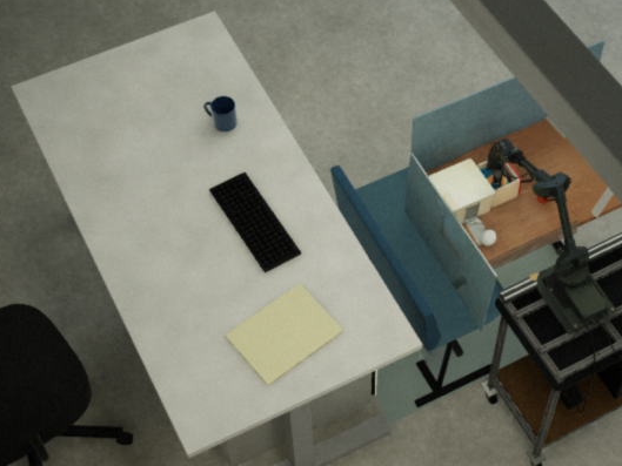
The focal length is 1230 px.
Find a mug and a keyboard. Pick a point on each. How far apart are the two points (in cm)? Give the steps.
Mug: pixel (227, 108), depth ≈ 406.3 cm
Keyboard: pixel (238, 203), depth ≈ 387.6 cm
Difference across the image ≈ 32.2 cm
Depth difference = 406.3 - 387.6 = 18.7 cm
Straight-line distance = sqrt(difference across the image^2 + depth difference^2) = sqrt(32.2^2 + 18.7^2) = 37.2 cm
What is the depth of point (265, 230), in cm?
382.1
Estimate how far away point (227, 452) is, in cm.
407.4
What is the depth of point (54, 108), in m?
4.10
